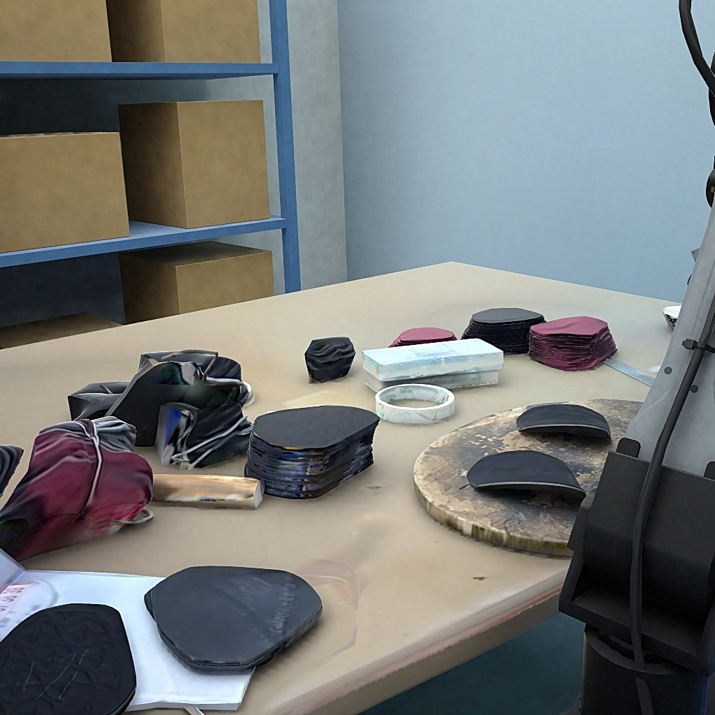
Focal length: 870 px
**Question:** Say the depth of the white tape ring seen at (411,413). A rough figure will do.
**Answer:** 95 centimetres

**Question:** How far is the dark insole seen at (560,477) away from point (595,241)? A rough figure will do.
**Answer:** 210 centimetres

**Question:** How far away from the viewer does the dark insole seen at (560,477) sit? A rough figure will do.
**Answer:** 77 centimetres

**Question:** If you stretched a string from the plastic box seen at (473,371) straight to the white tape ring seen at (411,413), how long would it be? A rough figure will do.
**Answer:** 14 centimetres

